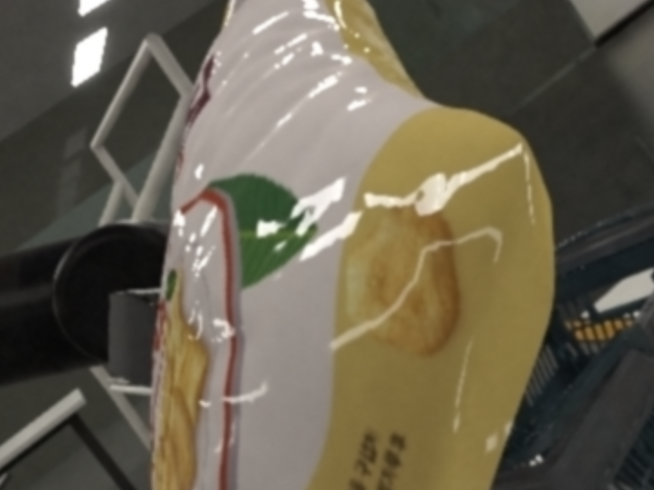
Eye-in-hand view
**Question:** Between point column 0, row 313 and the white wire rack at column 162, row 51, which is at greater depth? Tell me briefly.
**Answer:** The white wire rack at column 162, row 51 is deeper.

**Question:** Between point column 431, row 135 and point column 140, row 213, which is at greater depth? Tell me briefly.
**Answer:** Point column 140, row 213 is deeper.

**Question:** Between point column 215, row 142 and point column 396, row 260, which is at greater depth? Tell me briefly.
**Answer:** Point column 215, row 142 is deeper.

